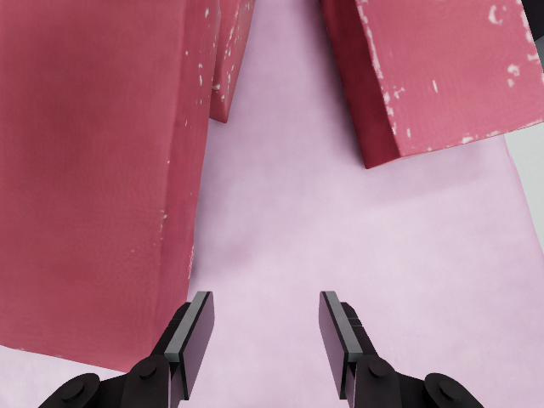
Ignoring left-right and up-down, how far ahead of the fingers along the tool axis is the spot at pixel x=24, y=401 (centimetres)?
5.2cm
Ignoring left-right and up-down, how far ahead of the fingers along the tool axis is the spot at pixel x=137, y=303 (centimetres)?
1.9cm
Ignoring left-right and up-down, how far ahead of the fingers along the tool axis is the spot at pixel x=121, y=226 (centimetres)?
2.1cm
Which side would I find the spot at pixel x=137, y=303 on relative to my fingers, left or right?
left
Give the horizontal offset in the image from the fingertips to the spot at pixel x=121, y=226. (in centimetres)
8.1cm to the left
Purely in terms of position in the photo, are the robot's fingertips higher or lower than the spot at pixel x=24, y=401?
higher
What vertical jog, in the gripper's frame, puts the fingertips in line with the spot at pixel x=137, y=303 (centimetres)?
1.2cm down
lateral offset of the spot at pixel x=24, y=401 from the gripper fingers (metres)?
0.220m to the left
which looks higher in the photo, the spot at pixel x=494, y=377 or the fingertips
the fingertips
